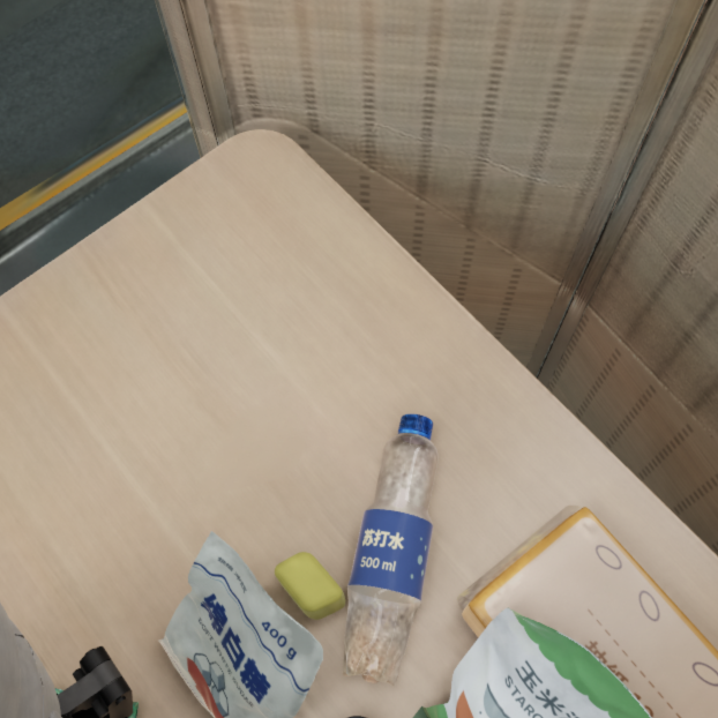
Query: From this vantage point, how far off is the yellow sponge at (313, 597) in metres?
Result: 0.681 m
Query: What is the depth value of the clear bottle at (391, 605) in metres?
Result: 0.687 m
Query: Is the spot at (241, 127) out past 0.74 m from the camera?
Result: yes
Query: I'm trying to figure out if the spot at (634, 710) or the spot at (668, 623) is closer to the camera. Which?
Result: the spot at (634, 710)
